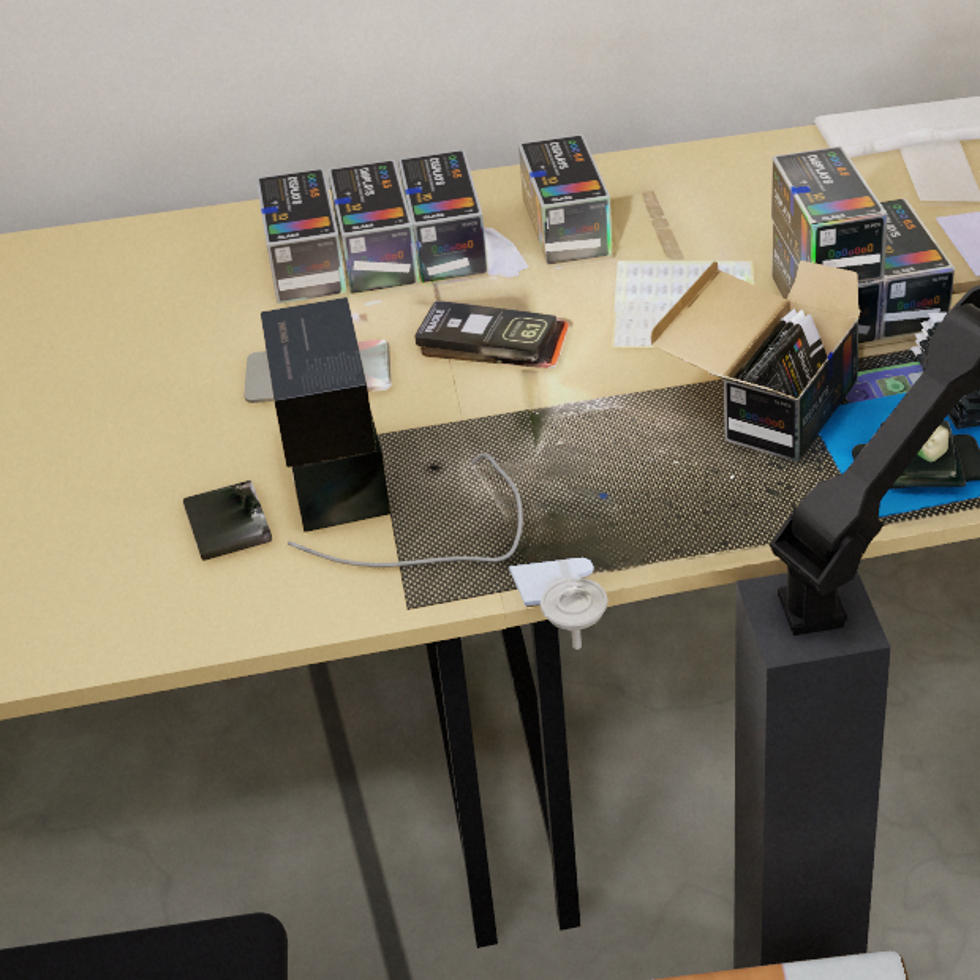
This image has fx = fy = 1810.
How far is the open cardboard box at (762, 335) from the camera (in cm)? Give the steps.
True span ~ 24.3 cm
Edge pixels: (692, 284), (845, 396)
Span in the image = sqrt((845 - 692)**2 + (396 - 284)**2) = 190 px
Distance = focal length * true span / span in the image = 1810 * 24.3 / 190 = 231.5 cm
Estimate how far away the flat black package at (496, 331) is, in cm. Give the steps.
True span ~ 17.6 cm
Edge pixels: (422, 322), (548, 338)
Span in the image = sqrt((548 - 422)**2 + (338 - 322)**2) = 127 px
Distance = focal length * true span / span in the image = 1810 * 17.6 / 127 = 250.8 cm
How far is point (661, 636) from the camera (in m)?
3.059
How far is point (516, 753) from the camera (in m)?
2.860
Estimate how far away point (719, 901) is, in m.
2.629
